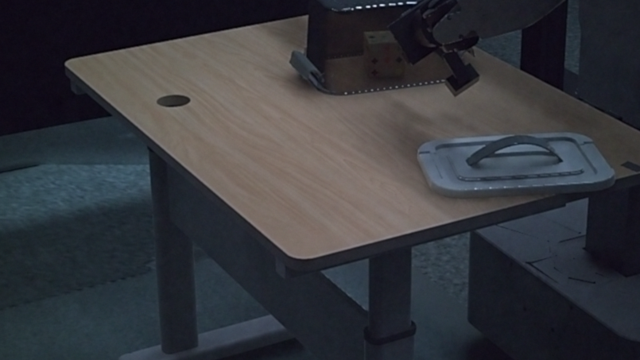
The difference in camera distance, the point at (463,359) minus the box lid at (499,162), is 2.3 ft.
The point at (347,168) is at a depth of 6.8 ft.
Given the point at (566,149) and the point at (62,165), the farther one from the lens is the point at (62,165).
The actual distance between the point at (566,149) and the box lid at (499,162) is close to 0.3 ft.
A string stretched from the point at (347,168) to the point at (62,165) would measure 5.4 ft.
